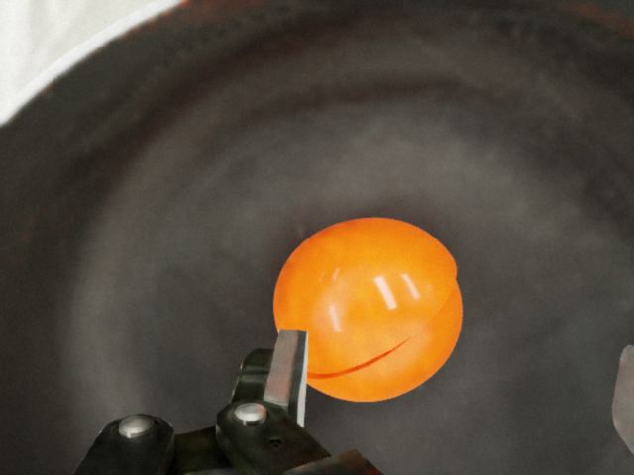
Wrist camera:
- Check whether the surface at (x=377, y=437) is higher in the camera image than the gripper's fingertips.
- Nope
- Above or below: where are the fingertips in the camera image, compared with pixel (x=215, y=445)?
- Above
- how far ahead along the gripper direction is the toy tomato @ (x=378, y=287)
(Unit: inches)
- 0.6 inches
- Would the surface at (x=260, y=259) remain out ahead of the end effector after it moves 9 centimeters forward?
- Nope
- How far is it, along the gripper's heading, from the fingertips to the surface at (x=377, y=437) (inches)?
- 2.5 inches
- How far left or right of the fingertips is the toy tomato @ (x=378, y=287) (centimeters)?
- Left: 1.9 centimeters
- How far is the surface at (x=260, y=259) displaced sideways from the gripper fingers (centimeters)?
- Left: 5.7 centimeters
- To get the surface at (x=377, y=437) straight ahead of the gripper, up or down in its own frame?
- Down
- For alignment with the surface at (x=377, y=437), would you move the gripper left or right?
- Left
